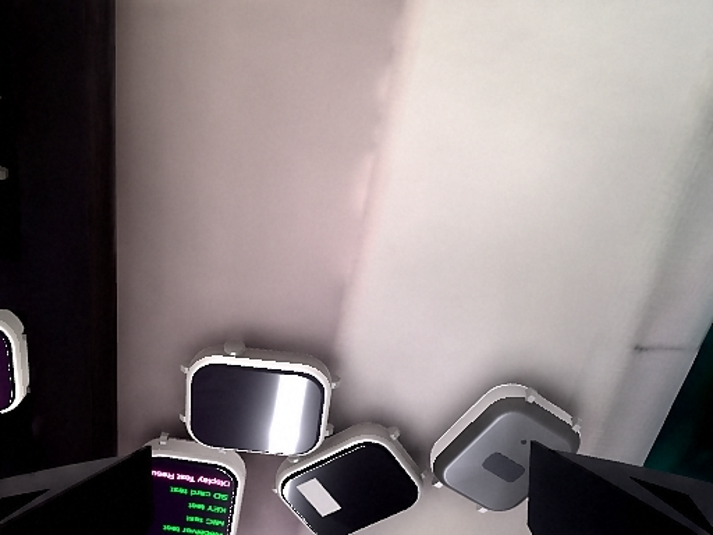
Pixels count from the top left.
Q1. The gripper needs to line up with the watch at <489, 471>; what side-to-side move does that take?
A1. Right: 4.5 centimetres

Q2. Which way to point <490, 103> from the tool tip, left or right?
A2. Right

Q3. Which way and how far, horizontally and vertically, to line the fingers up with point <206, 11>?
A3. Left: 3.6 centimetres, up: 7.0 centimetres

